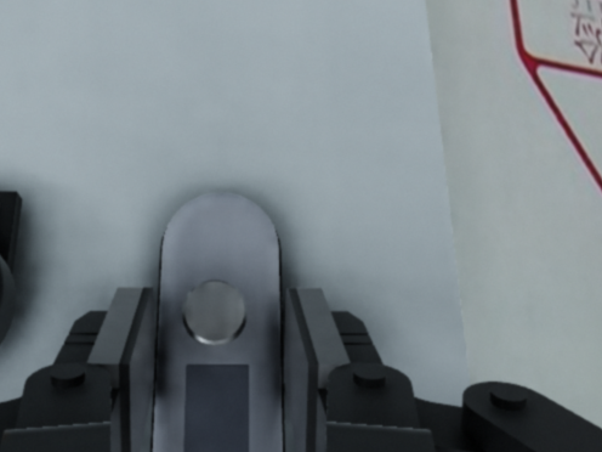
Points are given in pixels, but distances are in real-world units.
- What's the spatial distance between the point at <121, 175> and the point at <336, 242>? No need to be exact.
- ~0.05m
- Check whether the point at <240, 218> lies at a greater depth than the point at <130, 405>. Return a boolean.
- true
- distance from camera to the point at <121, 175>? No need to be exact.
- ~0.18m
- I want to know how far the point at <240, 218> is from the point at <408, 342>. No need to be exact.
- ~0.04m
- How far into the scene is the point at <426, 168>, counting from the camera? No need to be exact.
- ~0.18m
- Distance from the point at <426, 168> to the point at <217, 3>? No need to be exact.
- ~0.07m
